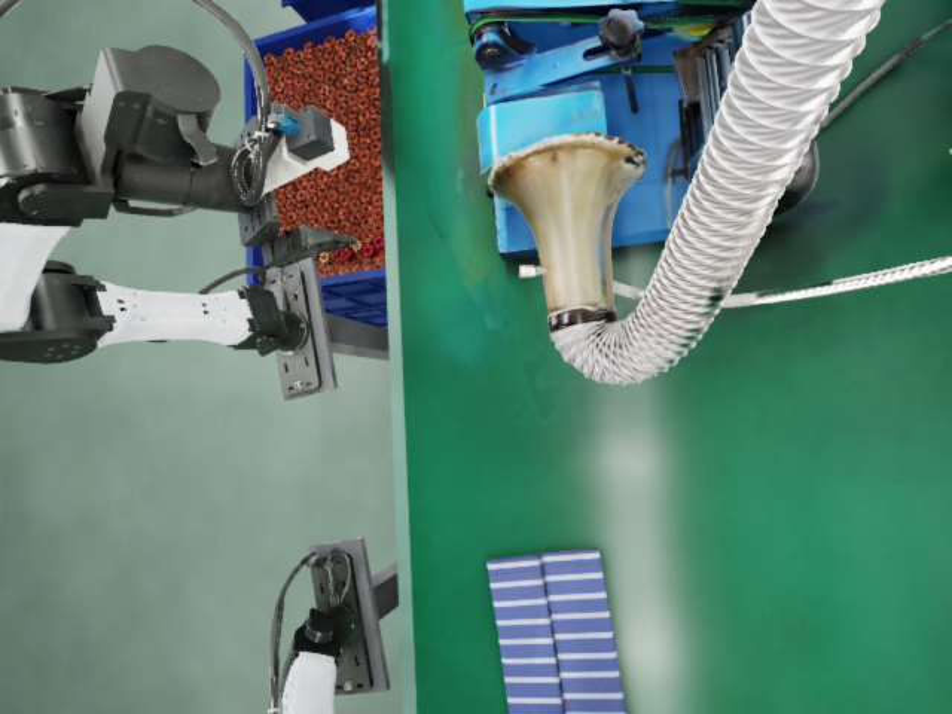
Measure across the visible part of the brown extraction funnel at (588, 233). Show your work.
True size ≈ 20.6 cm
Endpoints: (554, 135), (618, 318)
Size in pixels = √((618 - 554)² + (318 - 135)²) = 194 px
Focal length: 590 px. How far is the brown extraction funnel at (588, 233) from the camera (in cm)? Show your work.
Depth = focal length · true size / size in pixels = 590 · 20.6 / 194 = 62.6 cm
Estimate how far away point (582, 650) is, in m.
0.781
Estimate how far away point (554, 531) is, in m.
0.812
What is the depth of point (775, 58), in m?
0.363
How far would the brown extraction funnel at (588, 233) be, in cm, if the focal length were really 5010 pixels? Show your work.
Depth = focal length · true size / size in pixels = 5010 · 20.6 / 194 = 532.0 cm
